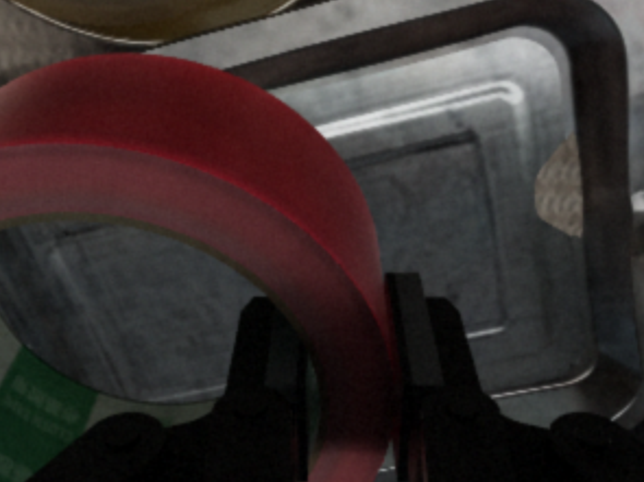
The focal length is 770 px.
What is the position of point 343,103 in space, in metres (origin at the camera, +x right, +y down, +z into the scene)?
(0.007, -0.043, 0.239)

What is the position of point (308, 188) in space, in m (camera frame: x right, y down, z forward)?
(-0.002, -0.009, 0.128)

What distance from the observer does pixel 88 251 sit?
266 millimetres

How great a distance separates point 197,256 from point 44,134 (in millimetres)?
157

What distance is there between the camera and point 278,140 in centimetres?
13.4

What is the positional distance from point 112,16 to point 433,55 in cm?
10.0

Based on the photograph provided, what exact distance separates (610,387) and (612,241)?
0.214 ft

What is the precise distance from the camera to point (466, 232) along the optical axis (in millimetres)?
262

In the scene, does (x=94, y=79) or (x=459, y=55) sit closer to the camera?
(x=94, y=79)

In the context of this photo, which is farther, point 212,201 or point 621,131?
point 621,131

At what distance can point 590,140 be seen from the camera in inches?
9.48

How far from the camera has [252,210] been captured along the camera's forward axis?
0.114m

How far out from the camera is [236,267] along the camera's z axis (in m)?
0.119

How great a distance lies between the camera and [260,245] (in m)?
0.117

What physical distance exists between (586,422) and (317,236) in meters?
0.048

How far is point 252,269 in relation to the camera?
0.120m

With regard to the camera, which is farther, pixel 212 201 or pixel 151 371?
pixel 151 371
